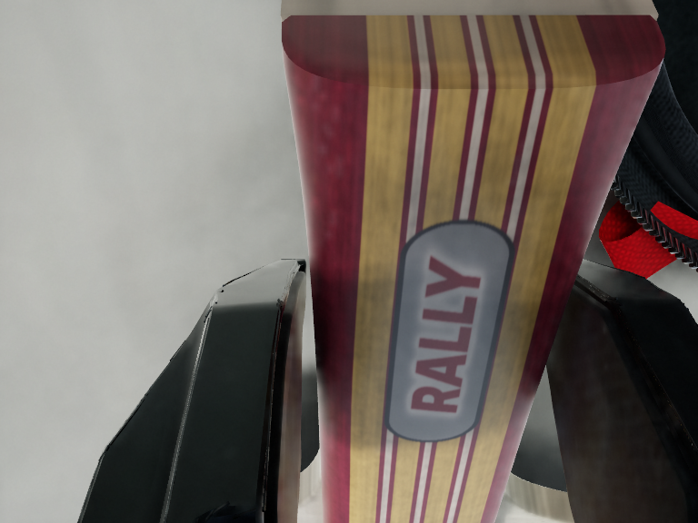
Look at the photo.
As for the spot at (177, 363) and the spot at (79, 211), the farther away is the spot at (79, 211).
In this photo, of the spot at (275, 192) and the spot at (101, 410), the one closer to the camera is the spot at (275, 192).
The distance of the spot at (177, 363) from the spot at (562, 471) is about 13.9 cm.
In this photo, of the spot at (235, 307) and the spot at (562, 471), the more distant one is the spot at (562, 471).
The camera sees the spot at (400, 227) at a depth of 7.0 cm.
